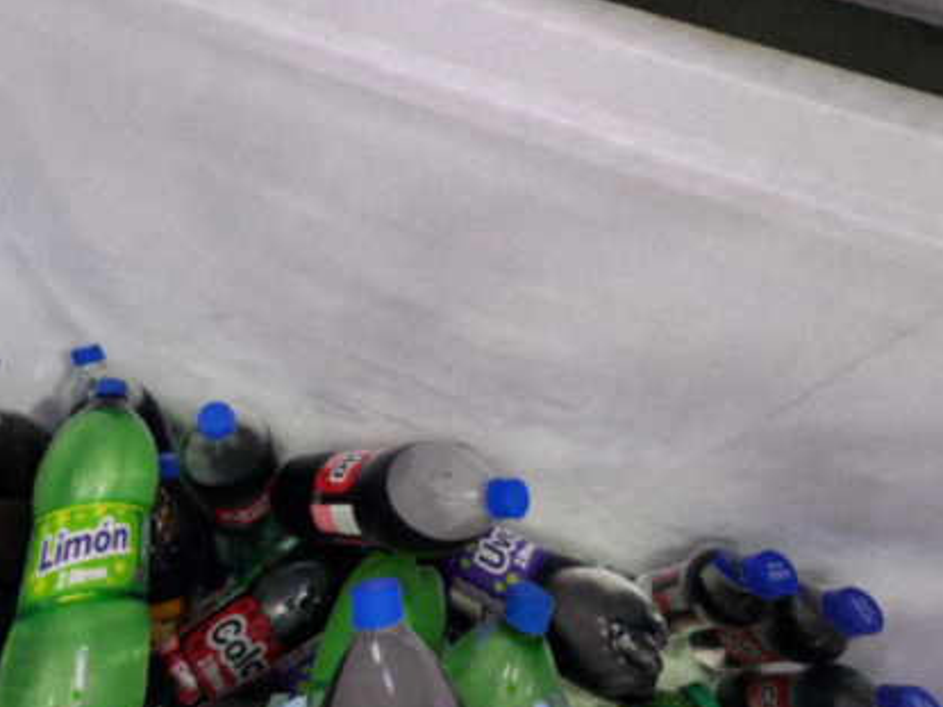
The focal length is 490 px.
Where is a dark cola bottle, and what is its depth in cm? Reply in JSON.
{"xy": [319, 505], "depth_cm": 47.0}
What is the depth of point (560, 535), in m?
0.51
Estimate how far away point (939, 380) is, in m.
0.21
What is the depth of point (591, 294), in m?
0.25
